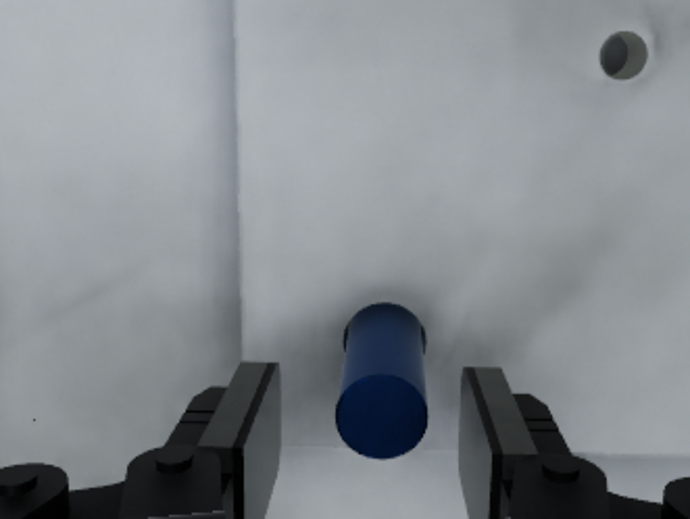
Give the 3D distance separating the surface at [234, 499] and the surface at [297, 301].

2.3 inches

Report the point-to-point distance between the surface at [319, 101] and the blue peg @ [386, 363].

2.1 inches

Compute the norm of the vector from the surface at [23, 411] to the surface at [547, 438].

5.0 inches

The blue peg @ [386, 363] further away than the surface at [330, 328]?

nope

Does the camera see the surface at [23, 411] at a greater distance than the surface at [234, 499]?

yep

Range to the surface at [319, 101]?

6.3 inches

